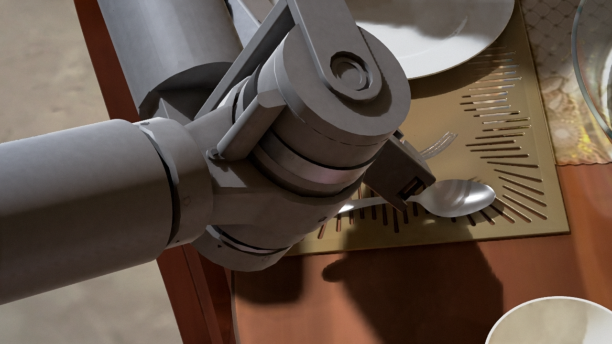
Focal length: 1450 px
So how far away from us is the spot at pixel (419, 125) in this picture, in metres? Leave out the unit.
1.385

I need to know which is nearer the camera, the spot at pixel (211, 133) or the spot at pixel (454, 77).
spot at pixel (211, 133)

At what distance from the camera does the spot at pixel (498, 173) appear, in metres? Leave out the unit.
1.331

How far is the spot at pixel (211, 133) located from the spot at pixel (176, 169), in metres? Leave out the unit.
0.047

